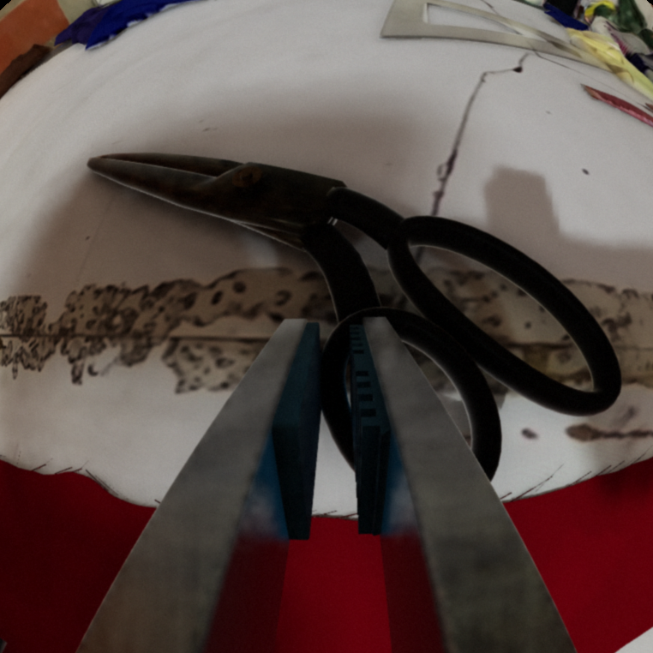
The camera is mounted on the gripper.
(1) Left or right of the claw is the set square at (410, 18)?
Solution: Right
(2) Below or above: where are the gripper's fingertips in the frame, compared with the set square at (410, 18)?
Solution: Below
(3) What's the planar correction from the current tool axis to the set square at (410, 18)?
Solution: Right 0.063 metres / up 0.242 metres
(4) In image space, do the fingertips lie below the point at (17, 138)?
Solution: Yes
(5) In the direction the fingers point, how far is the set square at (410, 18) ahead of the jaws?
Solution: 0.181 metres
